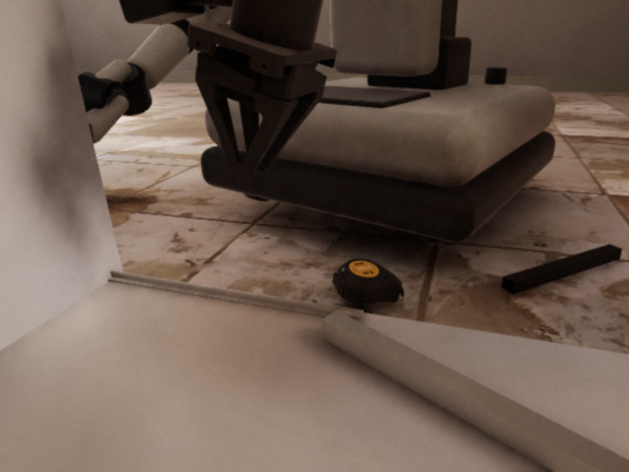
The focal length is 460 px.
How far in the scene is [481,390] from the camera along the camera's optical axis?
0.881 feet

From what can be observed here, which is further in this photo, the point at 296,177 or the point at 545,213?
the point at 545,213

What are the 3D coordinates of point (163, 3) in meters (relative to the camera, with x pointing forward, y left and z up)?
(0.319, 0.099, 0.154)

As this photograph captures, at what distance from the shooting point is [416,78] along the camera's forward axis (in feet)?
2.66

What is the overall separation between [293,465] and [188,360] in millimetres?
123

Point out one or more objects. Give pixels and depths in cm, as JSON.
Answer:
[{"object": "black bar", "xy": [512, 284], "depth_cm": 55.6}]

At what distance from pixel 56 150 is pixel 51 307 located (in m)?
0.13

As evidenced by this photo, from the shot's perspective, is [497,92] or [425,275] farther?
[497,92]

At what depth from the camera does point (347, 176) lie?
2.089ft

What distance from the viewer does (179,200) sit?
2.983 feet

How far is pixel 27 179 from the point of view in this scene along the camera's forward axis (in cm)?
36.6

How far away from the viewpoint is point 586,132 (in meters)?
1.40

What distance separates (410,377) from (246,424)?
10.5 cm

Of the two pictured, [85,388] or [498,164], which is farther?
[498,164]

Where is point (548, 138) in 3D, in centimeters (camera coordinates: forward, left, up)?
(84.2, -44.4, 18.5)

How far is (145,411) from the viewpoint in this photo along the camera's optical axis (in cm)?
29.5

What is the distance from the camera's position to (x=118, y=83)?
69.3 cm

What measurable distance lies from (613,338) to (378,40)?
52.5 cm
